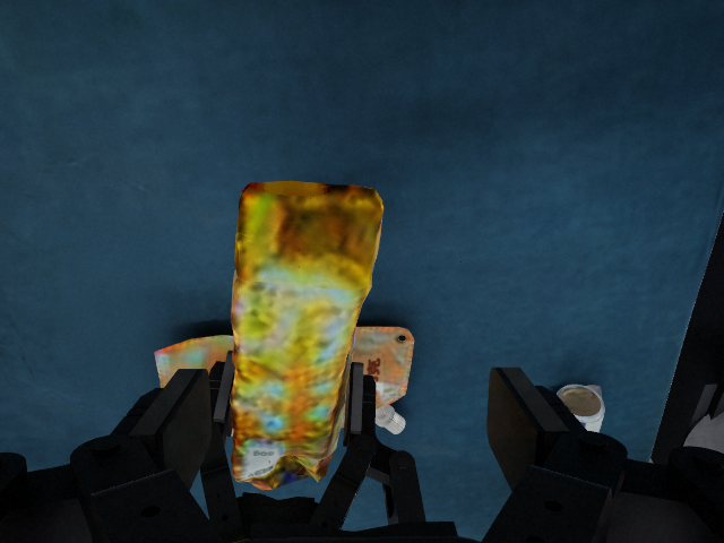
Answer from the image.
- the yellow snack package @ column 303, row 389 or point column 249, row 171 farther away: Point column 249, row 171.
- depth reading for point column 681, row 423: 501 mm.
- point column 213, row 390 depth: 275 mm.
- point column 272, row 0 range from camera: 284 mm.
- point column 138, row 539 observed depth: 74 mm.
